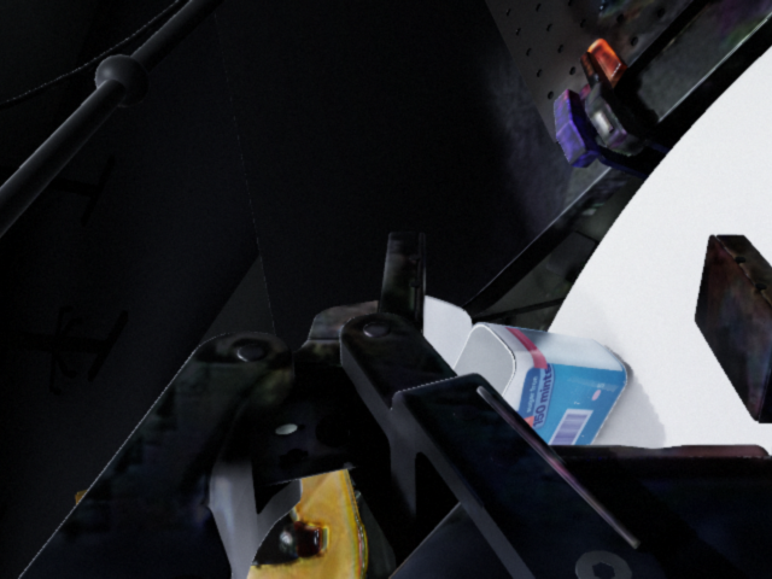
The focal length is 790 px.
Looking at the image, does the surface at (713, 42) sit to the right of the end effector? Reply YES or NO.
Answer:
YES
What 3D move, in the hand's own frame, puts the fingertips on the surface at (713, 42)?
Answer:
right by 0.158 m, then down by 0.022 m, then forward by 0.371 m
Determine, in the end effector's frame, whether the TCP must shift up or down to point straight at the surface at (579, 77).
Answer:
down
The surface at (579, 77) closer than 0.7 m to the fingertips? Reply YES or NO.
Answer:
YES
